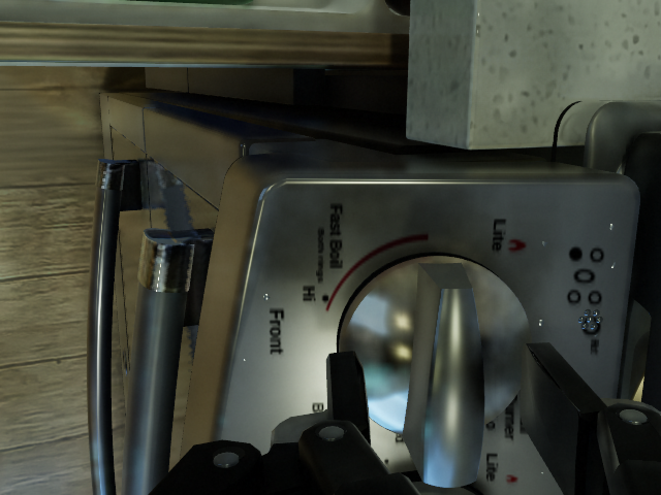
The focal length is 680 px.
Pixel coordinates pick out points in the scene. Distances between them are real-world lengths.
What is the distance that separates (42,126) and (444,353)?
959 millimetres

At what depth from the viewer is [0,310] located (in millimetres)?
1020

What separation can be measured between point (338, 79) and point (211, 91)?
0.736ft

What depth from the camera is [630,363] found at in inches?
11.67

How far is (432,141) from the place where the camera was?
0.221m

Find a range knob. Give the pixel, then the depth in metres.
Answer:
(400,324), 0.177 metres

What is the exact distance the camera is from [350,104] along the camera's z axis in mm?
377

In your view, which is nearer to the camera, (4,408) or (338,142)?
(338,142)

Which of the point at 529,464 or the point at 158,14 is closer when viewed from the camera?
the point at 529,464

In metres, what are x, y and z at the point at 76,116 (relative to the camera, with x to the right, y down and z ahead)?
(-0.372, -0.193, 1.000)

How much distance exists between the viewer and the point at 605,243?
0.629 feet

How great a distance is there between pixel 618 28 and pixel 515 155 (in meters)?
0.051

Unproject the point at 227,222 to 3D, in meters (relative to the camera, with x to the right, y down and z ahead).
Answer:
(-0.032, -0.008, 0.211)

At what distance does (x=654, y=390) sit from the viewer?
0.673 ft

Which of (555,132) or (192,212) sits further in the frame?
(192,212)

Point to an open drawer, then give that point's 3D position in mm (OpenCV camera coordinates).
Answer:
[92,43], at (-77, -66, 220)

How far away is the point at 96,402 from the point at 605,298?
54.1 cm

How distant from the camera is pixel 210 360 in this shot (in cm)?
21.3

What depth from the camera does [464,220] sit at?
189mm
